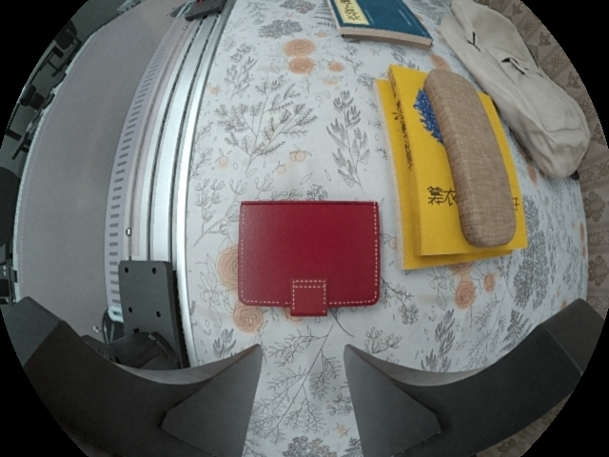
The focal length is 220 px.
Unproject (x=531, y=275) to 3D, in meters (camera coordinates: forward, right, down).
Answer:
(0.161, 0.288, 0.060)

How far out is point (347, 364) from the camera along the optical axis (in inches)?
3.88

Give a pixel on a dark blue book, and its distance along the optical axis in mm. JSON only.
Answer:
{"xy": [421, 46], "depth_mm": 194}

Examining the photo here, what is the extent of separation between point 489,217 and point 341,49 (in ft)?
0.795

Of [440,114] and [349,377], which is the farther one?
[440,114]

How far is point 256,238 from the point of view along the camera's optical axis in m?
0.156

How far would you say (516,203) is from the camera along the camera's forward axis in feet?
0.470

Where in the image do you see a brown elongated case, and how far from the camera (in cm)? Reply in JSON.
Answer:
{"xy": [481, 206], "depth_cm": 12.0}

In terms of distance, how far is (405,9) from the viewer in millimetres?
184

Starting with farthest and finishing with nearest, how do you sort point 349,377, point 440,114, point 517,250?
point 517,250
point 440,114
point 349,377

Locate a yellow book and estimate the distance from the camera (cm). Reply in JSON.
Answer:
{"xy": [389, 129], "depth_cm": 16.8}

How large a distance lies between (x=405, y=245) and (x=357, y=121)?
0.122 metres

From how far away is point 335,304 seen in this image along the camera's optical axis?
0.150 metres

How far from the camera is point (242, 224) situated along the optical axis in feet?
0.517

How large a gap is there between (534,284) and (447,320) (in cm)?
16.4

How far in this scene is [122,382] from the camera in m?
0.019

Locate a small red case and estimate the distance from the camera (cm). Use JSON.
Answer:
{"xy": [322, 256], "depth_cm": 15.4}

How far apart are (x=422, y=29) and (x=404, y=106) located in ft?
0.616

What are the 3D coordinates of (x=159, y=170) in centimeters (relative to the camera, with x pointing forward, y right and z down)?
(18.6, -15.2, -6.0)

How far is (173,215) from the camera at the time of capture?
186 millimetres

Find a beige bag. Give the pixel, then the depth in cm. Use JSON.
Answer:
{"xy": [492, 78], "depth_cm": 16.4}

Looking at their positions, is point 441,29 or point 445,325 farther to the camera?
point 441,29
